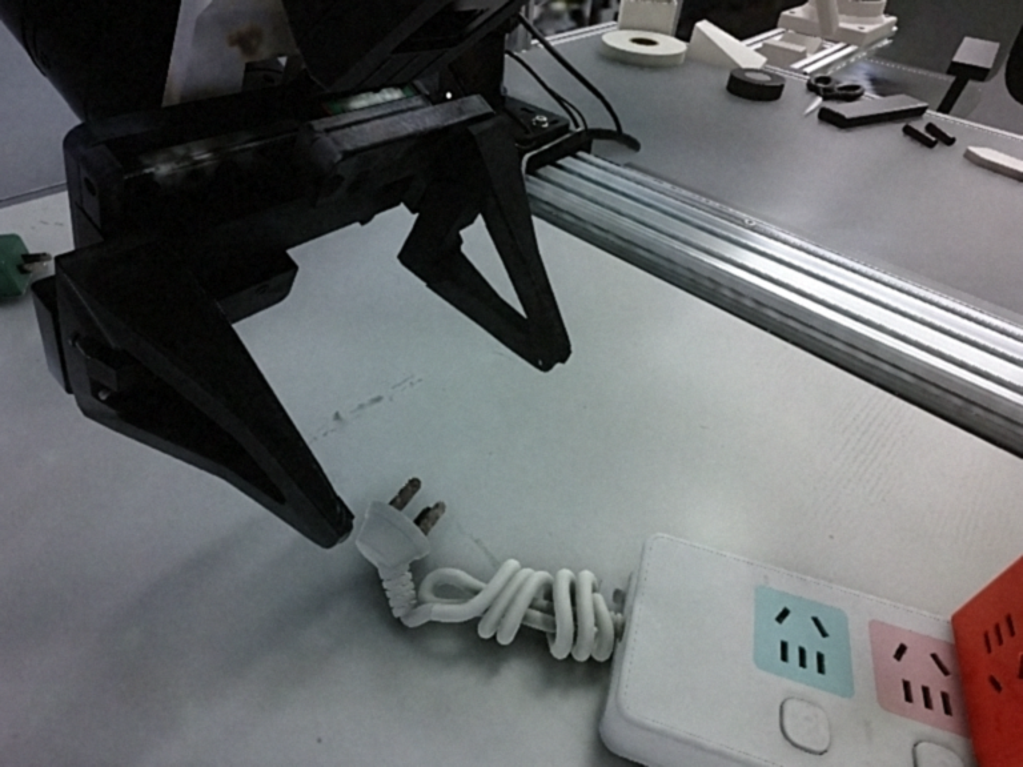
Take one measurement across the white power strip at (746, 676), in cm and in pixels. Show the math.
Physical span ≈ 21.7 cm
Opposite edges: (377, 566), (972, 744)
Apparent span = √((972 − 377)² + (744 − 566)²) = 621 px
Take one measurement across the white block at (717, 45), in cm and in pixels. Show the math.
Physical span ≈ 10.3 cm
Opposite edges: (691, 37), (765, 60)
Apparent span = √((765 − 691)² + (60 − 37)²) = 77 px
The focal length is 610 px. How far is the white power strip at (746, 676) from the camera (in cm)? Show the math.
Distance = focal length × physical span ÷ apparent span = 610 × 21.7 ÷ 621 = 21.3 cm
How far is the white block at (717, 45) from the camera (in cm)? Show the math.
Distance = focal length × physical span ÷ apparent span = 610 × 10.3 ÷ 77 = 81.6 cm
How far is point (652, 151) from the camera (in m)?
0.597
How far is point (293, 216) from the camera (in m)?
0.180
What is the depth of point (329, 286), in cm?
42.1
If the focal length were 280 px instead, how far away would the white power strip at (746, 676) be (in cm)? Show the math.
Distance = focal length × physical span ÷ apparent span = 280 × 21.7 ÷ 621 = 9.8 cm
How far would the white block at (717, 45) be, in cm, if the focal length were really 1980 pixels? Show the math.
Distance = focal length × physical span ÷ apparent span = 1980 × 10.3 ÷ 77 = 264.9 cm
